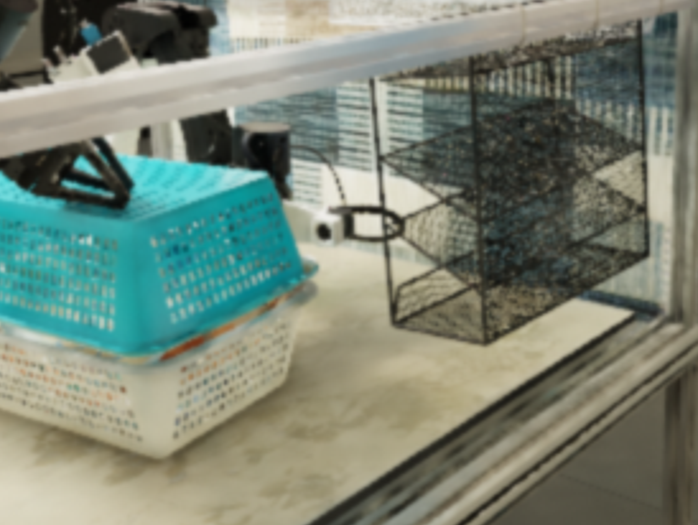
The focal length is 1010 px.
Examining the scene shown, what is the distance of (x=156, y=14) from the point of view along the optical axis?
1237 mm

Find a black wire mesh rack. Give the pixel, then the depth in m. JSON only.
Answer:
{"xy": [536, 307], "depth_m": 0.987}

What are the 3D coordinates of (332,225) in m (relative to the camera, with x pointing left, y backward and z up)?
(0.018, -1.128, 0.042)

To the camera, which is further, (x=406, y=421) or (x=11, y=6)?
(x=406, y=421)

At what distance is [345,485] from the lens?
2.856 feet

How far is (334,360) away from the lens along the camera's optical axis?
1.120 metres

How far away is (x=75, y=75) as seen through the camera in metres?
0.872

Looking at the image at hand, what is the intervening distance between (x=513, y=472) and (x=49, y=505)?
40.3 cm

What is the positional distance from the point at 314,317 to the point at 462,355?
0.215 metres

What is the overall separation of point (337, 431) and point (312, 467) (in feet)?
0.221

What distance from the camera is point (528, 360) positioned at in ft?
3.595

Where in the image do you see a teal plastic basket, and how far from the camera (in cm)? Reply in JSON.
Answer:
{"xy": [151, 212], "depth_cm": 88.2}

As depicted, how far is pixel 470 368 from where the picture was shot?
1.084m

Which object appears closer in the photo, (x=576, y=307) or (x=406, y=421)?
(x=406, y=421)

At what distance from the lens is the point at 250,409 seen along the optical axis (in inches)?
40.07

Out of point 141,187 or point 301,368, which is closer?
point 141,187

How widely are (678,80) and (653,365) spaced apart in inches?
12.91

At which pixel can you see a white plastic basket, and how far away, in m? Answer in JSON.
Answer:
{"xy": [161, 403], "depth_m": 0.896}

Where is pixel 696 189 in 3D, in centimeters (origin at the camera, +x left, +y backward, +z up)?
(-40.8, -117.0, 8.5)

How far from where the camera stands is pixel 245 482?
883 mm
